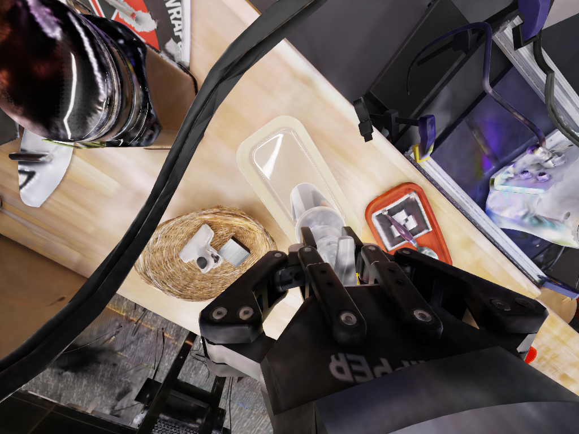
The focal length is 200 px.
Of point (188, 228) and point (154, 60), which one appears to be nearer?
point (154, 60)

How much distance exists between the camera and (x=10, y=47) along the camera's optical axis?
0.15 metres

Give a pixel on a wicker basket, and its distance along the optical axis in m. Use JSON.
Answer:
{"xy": [227, 218], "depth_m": 0.328}

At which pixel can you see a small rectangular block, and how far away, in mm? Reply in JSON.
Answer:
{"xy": [235, 250], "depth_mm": 364}

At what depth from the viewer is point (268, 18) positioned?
0.07 metres

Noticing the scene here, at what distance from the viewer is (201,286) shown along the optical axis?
0.39 m

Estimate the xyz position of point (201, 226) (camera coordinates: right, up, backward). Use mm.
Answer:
(-165, -18, -372)

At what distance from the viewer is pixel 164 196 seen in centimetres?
9.4

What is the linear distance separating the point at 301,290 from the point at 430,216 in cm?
38.3

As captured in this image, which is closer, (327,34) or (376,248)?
(376,248)

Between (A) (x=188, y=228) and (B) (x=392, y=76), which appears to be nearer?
(A) (x=188, y=228)

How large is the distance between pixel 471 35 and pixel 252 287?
664 millimetres

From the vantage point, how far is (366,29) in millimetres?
1091

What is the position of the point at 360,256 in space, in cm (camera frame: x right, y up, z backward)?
(4.6, -2.6, -12.8)

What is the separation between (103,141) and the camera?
21.4 cm

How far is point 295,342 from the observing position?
6.7cm

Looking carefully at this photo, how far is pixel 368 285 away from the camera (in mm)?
95

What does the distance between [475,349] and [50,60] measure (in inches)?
12.24

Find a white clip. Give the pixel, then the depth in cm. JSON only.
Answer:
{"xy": [197, 244], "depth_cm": 36.0}

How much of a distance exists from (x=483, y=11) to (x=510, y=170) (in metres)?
1.33
